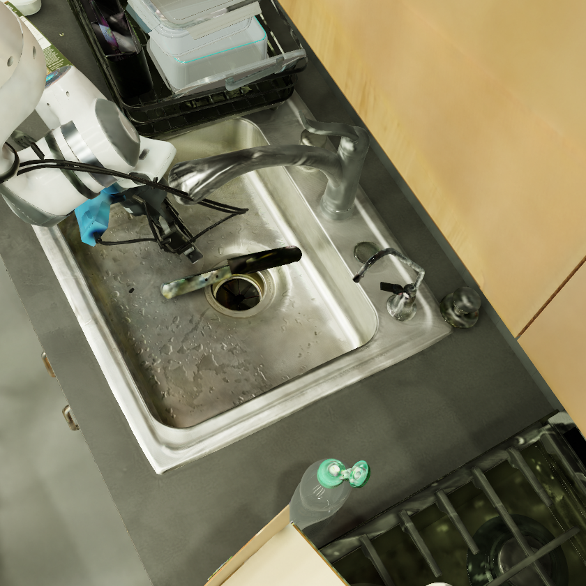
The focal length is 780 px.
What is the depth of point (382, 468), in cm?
108.6
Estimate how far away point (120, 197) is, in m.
1.135
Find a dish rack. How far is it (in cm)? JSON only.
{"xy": [289, 72], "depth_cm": 122.6}
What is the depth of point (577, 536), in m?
1.037
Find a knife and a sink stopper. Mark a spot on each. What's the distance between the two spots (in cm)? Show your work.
Knife: at (249, 260), depth ≈ 132.5 cm
Sink stopper: at (453, 307), depth ≈ 121.6 cm
Difference across the image ≈ 34.0 cm
Depth difference = 132.5 − 121.6 = 10.9 cm
Straight-line distance = √(difference across the image² + depth difference²) = √(34.0² + 10.9²) = 35.7 cm
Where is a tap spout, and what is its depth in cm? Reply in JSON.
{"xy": [211, 177], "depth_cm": 103.0}
